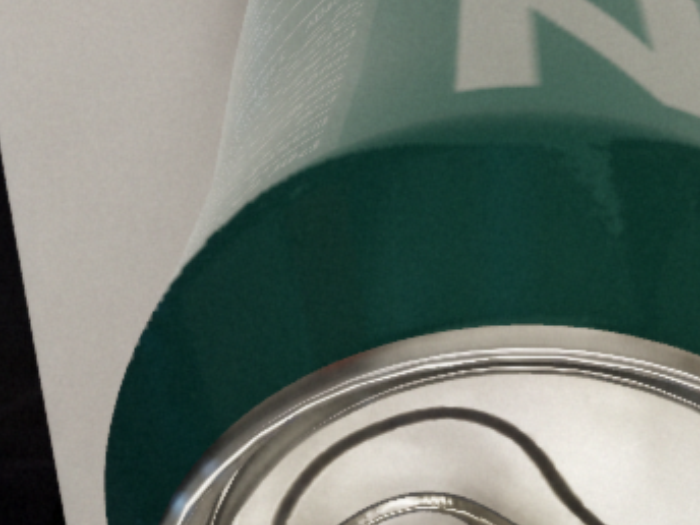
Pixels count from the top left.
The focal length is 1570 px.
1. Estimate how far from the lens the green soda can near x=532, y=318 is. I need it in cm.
about 9.7 cm
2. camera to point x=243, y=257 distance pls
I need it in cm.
about 10.9 cm
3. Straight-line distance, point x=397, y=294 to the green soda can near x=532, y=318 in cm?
about 0.9 cm
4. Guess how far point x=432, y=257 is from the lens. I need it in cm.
about 10.1 cm
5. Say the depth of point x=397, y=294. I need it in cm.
about 10.0 cm
